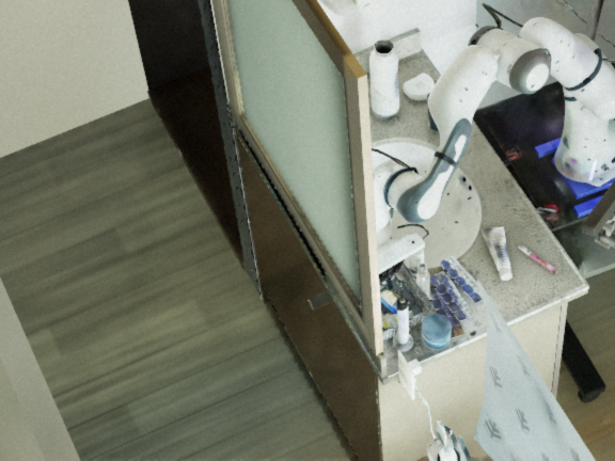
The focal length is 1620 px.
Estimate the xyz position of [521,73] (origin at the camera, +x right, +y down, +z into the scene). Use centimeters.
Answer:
(48.6, -35.8, 366.9)

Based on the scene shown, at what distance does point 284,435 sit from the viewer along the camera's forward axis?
4772 mm

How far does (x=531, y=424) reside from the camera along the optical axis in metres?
2.922

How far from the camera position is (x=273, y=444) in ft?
15.610

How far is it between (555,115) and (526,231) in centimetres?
47.6

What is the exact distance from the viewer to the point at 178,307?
198.99 inches

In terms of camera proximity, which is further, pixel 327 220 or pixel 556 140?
pixel 556 140

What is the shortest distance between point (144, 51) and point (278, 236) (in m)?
0.955

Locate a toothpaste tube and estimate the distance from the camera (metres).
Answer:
(498, 249), 4.007 metres

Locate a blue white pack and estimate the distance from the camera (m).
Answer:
(461, 280), 3.964 m

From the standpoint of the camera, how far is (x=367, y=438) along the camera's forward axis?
461.7cm

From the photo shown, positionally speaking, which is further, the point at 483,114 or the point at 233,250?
the point at 233,250

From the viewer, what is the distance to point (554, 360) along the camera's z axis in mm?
4250

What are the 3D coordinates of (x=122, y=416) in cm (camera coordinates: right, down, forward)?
(-55.5, 55.9, 484.6)

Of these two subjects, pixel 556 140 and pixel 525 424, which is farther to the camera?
pixel 556 140

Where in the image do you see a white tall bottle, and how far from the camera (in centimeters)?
[381, 99], 421.4 centimeters

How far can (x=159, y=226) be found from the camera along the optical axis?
523.9cm

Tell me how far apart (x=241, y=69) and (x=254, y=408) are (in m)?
1.284

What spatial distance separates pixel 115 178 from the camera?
17.596ft

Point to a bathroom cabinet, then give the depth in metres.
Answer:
[562, 314], 4.071 metres

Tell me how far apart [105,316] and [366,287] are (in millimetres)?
1659
